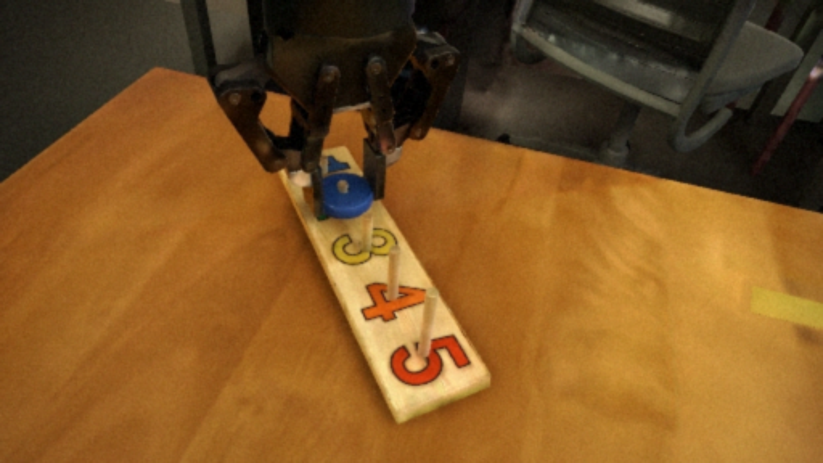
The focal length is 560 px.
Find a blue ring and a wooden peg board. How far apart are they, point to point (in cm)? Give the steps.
Blue ring: pixel (354, 200), depth ≈ 35.5 cm
Wooden peg board: pixel (365, 285), depth ≈ 32.7 cm
Gap in the image plane ≈ 5.2 cm
Depth gap = 35.5 − 32.7 = 2.8 cm
Distance = √(gap in the image plane² + depth gap²) = √(5.2² + 2.8²) = 5.9 cm
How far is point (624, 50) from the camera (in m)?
1.13
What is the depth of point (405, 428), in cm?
27.8
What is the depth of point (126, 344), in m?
0.30
